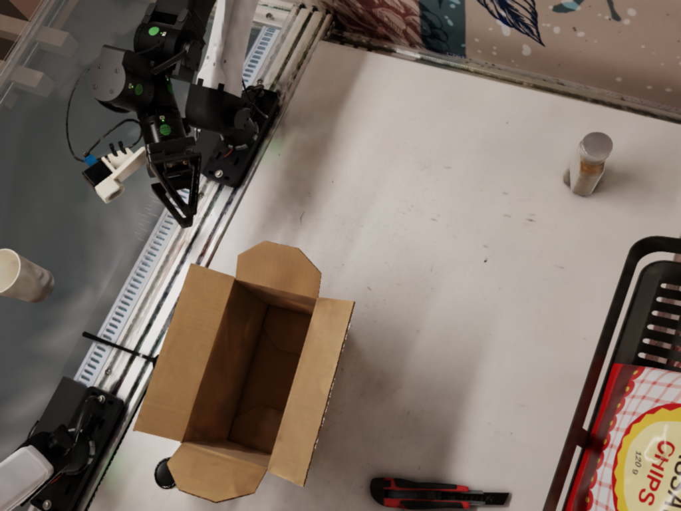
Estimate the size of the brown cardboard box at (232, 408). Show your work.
Physical size ≈ 33.3 cm
Edge pixels: (205, 499), (284, 244)
Size in pixels = sqrt((284 - 205)^2 + (499 - 244)^2) = 267 px
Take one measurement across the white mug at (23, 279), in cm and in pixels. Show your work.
Physical size ≈ 7.1 cm
Edge pixels: (20, 299), (28, 260)
Size in pixels = sqrt((28 - 20)^2 + (299 - 260)^2) = 40 px
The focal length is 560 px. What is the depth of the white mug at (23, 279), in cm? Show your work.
Distance from the camera = focal length * physical size / size in pixels = 560 * 7.1 / 40 = 99.4 cm
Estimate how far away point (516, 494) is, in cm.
79.2
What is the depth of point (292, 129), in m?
1.054
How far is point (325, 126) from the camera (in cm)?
104.2
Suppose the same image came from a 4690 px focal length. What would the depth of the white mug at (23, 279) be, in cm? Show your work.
Distance from the camera = focal length * physical size / size in pixels = 4690 * 7.1 / 40 = 832.5 cm
